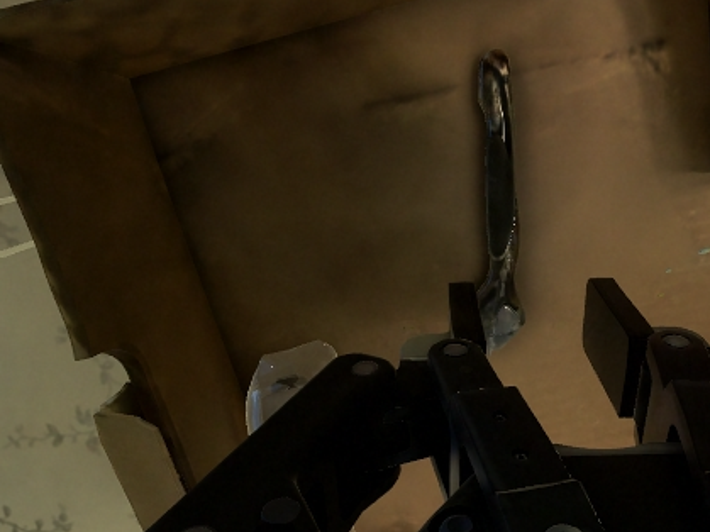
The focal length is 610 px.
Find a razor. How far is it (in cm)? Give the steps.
Location: (500, 134)
Opposite edges: (488, 52), (503, 346)
Span in the image = √((503 − 488)² + (346 − 52)²) = 294 px
Actual span ≈ 12.7 cm
Distance from the camera = focal length × actual span / span in the image = 610 × 12.7 / 294 = 26.4 cm
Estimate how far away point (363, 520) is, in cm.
32.4
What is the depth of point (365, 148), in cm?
26.8
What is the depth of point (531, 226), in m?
0.278
